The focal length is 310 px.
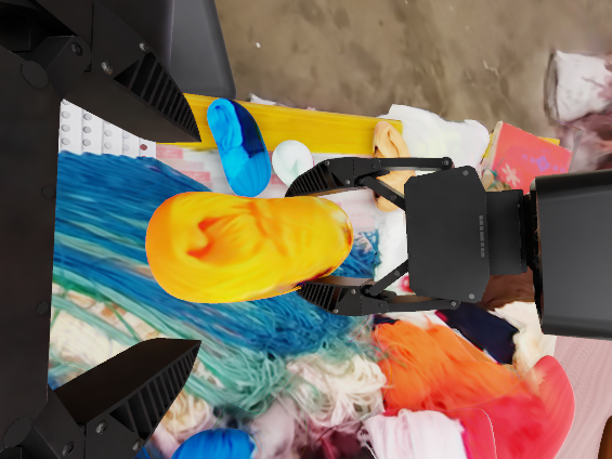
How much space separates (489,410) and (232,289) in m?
0.374

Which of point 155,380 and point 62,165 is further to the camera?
point 62,165

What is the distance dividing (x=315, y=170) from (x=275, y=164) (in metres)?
0.212

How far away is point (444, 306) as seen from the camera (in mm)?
196

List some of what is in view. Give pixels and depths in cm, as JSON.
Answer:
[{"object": "golden yarn skein", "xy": [290, 244], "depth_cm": 23.2}]

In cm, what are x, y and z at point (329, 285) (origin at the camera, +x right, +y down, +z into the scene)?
(2.0, 4.2, 23.5)

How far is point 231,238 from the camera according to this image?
8.48 inches

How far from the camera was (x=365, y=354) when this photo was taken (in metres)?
0.421

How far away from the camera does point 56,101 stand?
0.238 ft

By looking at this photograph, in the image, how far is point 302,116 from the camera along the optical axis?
1.508 feet

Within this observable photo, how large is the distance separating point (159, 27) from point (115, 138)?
8.26 inches

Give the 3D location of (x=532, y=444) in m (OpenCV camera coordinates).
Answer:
(0.271, 0.256, 0.347)

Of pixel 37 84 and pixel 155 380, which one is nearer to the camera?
pixel 37 84

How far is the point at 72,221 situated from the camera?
0.338 metres

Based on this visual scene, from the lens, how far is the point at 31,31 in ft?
0.293

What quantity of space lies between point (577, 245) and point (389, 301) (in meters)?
0.149

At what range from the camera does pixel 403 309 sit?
0.209 meters

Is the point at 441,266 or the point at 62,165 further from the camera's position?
the point at 62,165
